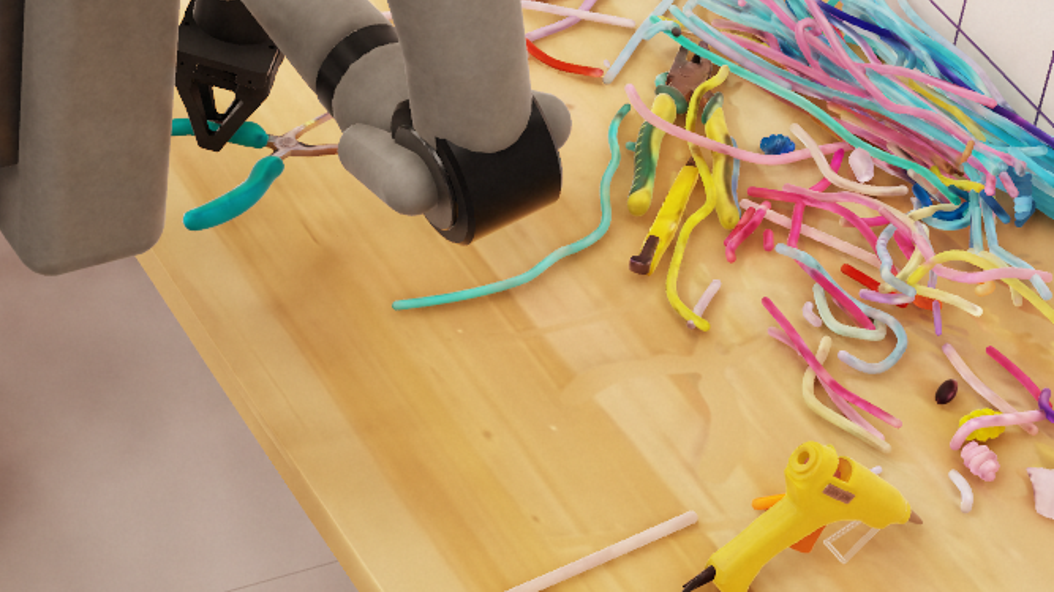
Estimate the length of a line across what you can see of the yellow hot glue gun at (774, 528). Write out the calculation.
Actual size ≈ 11.8 cm
Opposite edges: (705, 565), (878, 475)
Size in pixels = √((878 − 705)² + (565 − 475)²) = 195 px
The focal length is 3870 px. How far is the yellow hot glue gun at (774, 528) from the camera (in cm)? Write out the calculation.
Depth = focal length × actual size ÷ size in pixels = 3870 × 11.8 ÷ 195 = 234.2 cm
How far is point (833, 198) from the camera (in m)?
2.584
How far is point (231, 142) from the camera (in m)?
2.558
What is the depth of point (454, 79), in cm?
207.9
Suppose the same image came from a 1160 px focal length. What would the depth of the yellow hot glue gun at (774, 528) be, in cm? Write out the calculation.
Depth = focal length × actual size ÷ size in pixels = 1160 × 11.8 ÷ 195 = 70.2 cm
